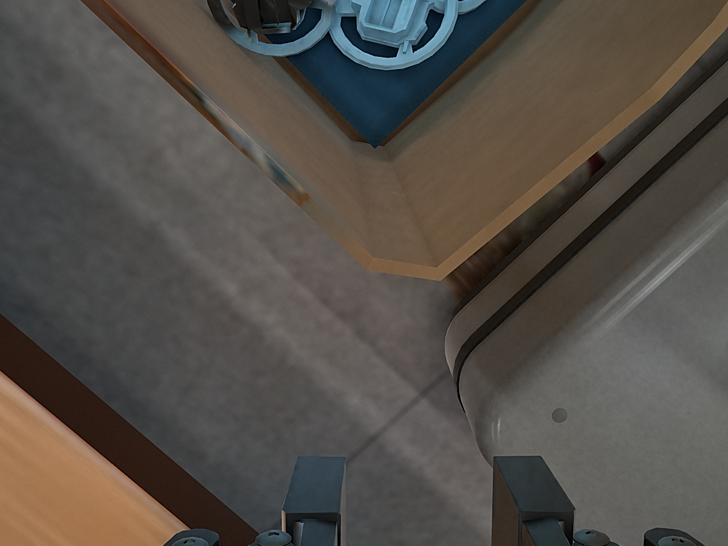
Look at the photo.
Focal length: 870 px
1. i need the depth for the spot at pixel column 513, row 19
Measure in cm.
Approx. 84.9cm
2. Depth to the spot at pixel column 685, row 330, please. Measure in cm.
Approx. 64.7cm
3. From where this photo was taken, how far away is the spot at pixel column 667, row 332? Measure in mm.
Approx. 647mm
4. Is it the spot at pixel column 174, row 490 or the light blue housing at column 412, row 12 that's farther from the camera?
The light blue housing at column 412, row 12
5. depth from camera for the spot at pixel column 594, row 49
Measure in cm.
Approx. 58.0cm
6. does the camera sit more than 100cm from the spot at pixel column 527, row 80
No
